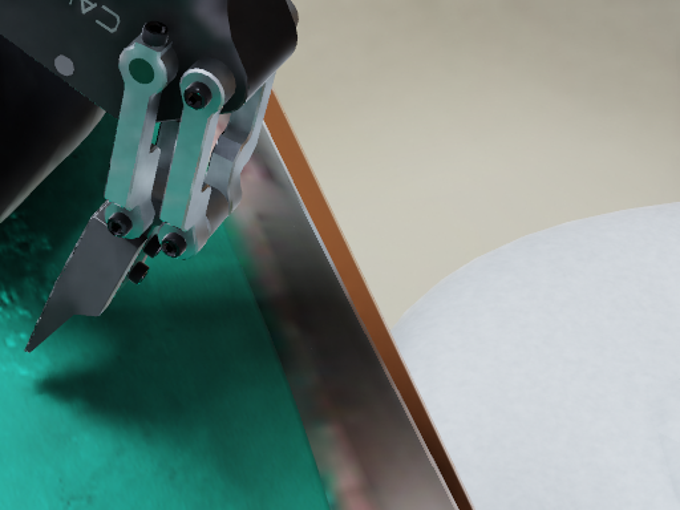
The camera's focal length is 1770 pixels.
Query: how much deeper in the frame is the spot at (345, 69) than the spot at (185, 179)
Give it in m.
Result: 1.04
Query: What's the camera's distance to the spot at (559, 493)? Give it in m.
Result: 0.81
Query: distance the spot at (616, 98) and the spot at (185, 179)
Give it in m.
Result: 1.12
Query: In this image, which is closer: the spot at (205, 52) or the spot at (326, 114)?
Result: spot at (205, 52)
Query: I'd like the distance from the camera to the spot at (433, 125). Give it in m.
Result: 1.38
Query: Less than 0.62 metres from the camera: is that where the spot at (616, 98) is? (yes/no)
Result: No.
